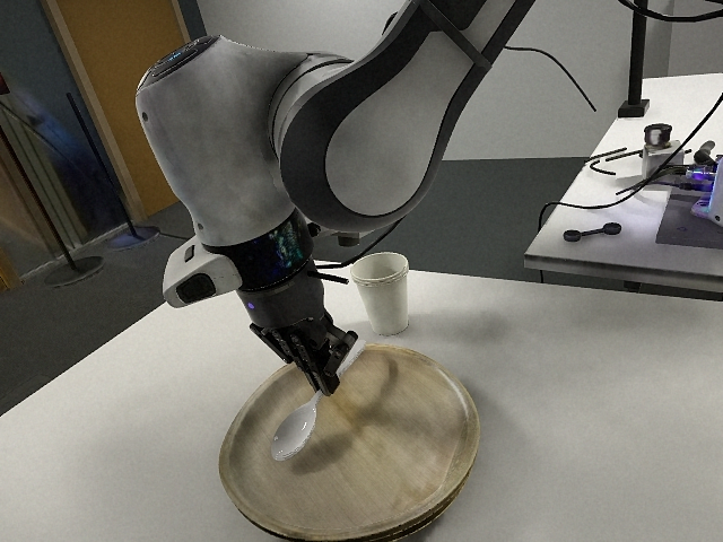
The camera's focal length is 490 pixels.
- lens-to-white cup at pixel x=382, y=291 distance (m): 0.643
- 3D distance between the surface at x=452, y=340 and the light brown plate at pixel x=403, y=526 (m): 0.293
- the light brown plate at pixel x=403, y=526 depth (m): 0.396
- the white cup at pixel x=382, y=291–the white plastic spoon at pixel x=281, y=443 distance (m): 0.232
